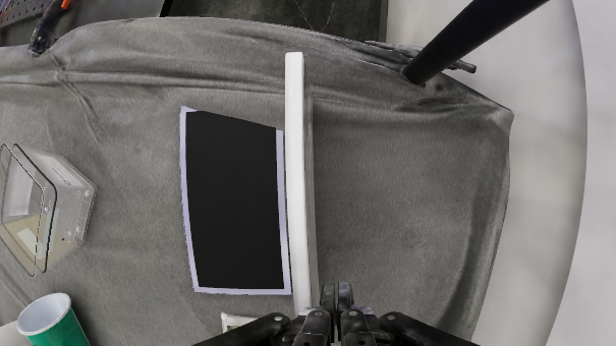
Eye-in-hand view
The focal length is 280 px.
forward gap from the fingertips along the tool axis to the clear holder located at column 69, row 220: 2 centimeters
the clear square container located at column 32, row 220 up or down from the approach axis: Up
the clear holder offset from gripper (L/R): Left by 27 centimeters
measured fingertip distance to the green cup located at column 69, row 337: 36 centimeters
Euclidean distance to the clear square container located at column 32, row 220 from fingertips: 36 centimeters
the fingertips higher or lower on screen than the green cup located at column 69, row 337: Higher
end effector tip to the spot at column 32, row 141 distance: 44 centimeters
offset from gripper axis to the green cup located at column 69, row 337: Left by 33 centimeters; down by 13 centimeters
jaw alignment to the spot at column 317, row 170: Left by 2 centimeters; up by 8 centimeters
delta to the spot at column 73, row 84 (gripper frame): Left by 30 centimeters; up by 18 centimeters; forward by 5 centimeters
